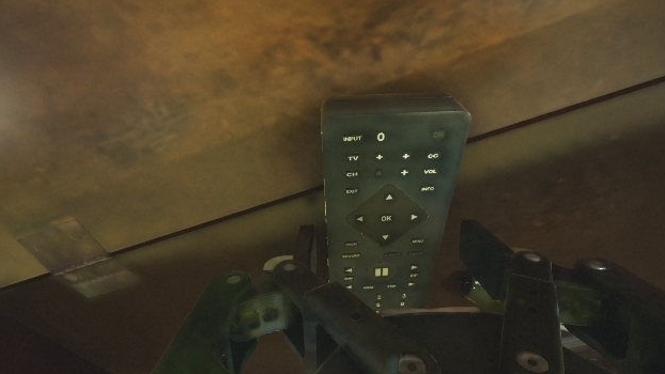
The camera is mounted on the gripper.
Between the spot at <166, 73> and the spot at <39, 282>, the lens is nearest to the spot at <166, 73>.
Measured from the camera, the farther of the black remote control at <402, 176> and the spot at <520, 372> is the black remote control at <402, 176>.
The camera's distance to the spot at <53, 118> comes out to 0.147 m.
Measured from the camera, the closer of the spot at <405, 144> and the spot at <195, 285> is the spot at <405, 144>.
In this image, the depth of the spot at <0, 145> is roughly 0.154 m.
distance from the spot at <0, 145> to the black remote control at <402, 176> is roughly 0.193 m
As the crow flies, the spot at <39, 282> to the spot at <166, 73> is 0.169 m.
